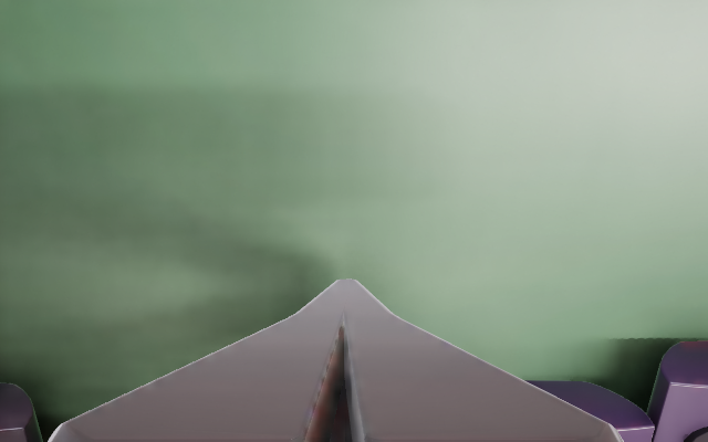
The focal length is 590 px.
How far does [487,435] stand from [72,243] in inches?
4.08

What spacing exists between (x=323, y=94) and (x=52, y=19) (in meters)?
0.048

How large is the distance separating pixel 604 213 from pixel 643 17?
37mm

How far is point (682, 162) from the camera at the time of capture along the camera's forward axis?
114 millimetres

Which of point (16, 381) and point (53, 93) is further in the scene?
point (16, 381)

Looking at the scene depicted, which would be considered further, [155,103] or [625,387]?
[625,387]

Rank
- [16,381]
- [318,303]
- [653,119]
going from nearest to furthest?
[318,303]
[653,119]
[16,381]

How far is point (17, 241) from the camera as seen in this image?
120 millimetres

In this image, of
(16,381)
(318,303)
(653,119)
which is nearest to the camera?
(318,303)

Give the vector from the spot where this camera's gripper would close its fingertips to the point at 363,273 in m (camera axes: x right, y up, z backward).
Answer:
(0.003, 0.006, -0.005)

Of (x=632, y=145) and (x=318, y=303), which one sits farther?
(x=632, y=145)

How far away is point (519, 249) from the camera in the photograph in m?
0.122

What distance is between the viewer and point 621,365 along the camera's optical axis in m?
0.134

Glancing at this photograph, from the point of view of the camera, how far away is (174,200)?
0.117m

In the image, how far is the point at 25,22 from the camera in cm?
10.3

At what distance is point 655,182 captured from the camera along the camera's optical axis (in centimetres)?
11.6

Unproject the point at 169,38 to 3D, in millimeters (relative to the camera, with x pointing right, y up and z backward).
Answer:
(-32, 32, -104)

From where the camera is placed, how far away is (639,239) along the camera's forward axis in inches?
4.77

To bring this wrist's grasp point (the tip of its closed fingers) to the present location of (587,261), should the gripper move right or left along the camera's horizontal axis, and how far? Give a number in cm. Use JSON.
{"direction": "right", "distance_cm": 5.0}

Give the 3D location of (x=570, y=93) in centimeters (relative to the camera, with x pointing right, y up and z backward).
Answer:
(4.0, 2.3, -10.9)

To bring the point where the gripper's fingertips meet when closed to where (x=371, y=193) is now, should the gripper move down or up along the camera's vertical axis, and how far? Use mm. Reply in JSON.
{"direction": "up", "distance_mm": 23}

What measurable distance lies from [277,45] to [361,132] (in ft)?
0.071

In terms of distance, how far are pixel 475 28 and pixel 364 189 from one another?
0.117 ft

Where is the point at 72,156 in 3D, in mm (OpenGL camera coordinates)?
(-54, 12, -113)

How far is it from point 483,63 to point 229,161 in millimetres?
51

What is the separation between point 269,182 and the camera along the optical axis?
11.5cm

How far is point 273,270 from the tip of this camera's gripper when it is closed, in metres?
0.018
